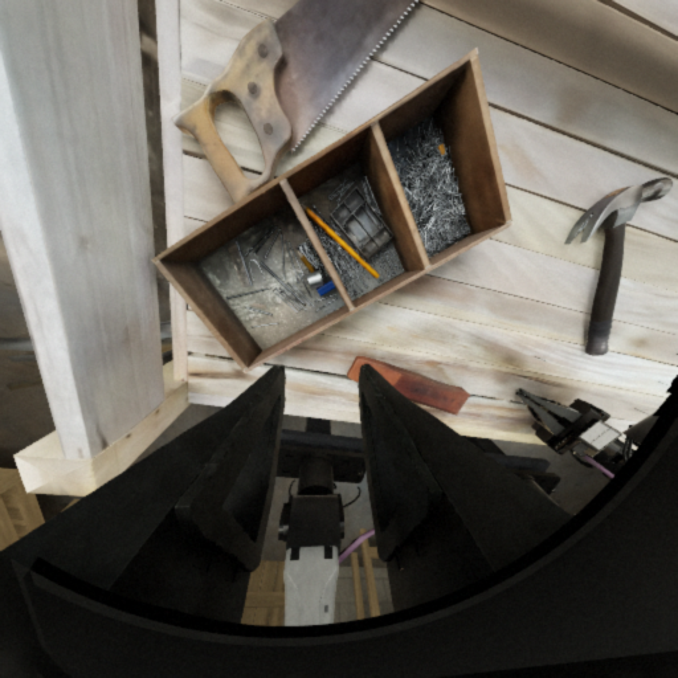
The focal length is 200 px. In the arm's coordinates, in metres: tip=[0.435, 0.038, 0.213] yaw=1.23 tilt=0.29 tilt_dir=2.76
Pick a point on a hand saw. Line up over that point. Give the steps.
Hand saw: pixel (291, 53)
Spot straight below the gripper: (322, 303)
Error right in the picture: about -0.034 m
Error up in the picture: about 0.275 m
Picture right, in the arm's axes = (cos(yaw), sin(yaw)) = (cos(1.23), sin(1.23)) = (0.334, 0.942)
Picture up, in the arm's axes = (-sin(yaw), cos(yaw)) = (-0.942, 0.334)
Move = error right * picture right + error up * picture up = -0.034 * (0.334, 0.942) + 0.275 * (-0.942, 0.334) = (-0.270, 0.060) m
New position = tip + move = (0.435, 0.038) + (-0.270, 0.060) = (0.165, 0.098) m
Length of the move = sqrt((-0.270)^2 + 0.060^2) = 0.277 m
Lined up already (within 0.02 m)? 0.277 >= 0.02, so no
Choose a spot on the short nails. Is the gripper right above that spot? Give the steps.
Short nails: pixel (442, 160)
Spot straight below the gripper: (322, 303)
Error right in the picture: about 0.156 m
Error up in the picture: about 0.189 m
Picture right, in the arm's axes = (cos(yaw), sin(yaw)) = (cos(1.23), sin(1.23)) = (0.334, 0.942)
Picture up, in the arm's axes = (-sin(yaw), cos(yaw)) = (-0.942, 0.334)
Move = error right * picture right + error up * picture up = 0.156 * (0.334, 0.942) + 0.189 * (-0.942, 0.334) = (-0.126, 0.210) m
New position = tip + move = (0.435, 0.038) + (-0.126, 0.210) = (0.309, 0.248) m
Length of the move = sqrt((-0.126)^2 + 0.210^2) = 0.245 m
Lined up (within 0.02 m)? 0.245 >= 0.02, so no
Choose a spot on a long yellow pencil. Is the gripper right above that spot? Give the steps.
Long yellow pencil: pixel (335, 236)
Spot straight below the gripper: (322, 303)
Error right in the picture: about 0.017 m
Error up in the picture: about 0.095 m
Picture right, in the arm's axes = (cos(yaw), sin(yaw)) = (cos(1.23), sin(1.23)) = (0.334, 0.942)
Picture up, in the arm's axes = (-sin(yaw), cos(yaw)) = (-0.942, 0.334)
Move = error right * picture right + error up * picture up = 0.017 * (0.334, 0.942) + 0.095 * (-0.942, 0.334) = (-0.084, 0.048) m
New position = tip + move = (0.435, 0.038) + (-0.084, 0.048) = (0.351, 0.086) m
Length of the move = sqrt((-0.084)^2 + 0.048^2) = 0.097 m
Lined up (within 0.02 m)? 0.097 >= 0.02, so no
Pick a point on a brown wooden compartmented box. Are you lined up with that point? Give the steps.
Brown wooden compartmented box: pixel (461, 88)
Spot straight below the gripper: (322, 303)
Error right in the picture: about 0.142 m
Error up in the picture: about 0.231 m
Picture right, in the arm's axes = (cos(yaw), sin(yaw)) = (cos(1.23), sin(1.23)) = (0.334, 0.942)
Picture up, in the arm's axes = (-sin(yaw), cos(yaw)) = (-0.942, 0.334)
Move = error right * picture right + error up * picture up = 0.142 * (0.334, 0.942) + 0.231 * (-0.942, 0.334) = (-0.170, 0.211) m
New position = tip + move = (0.435, 0.038) + (-0.170, 0.211) = (0.265, 0.249) m
Length of the move = sqrt((-0.170)^2 + 0.211^2) = 0.271 m
Lined up (within 0.02 m)? 0.271 >= 0.02, so no
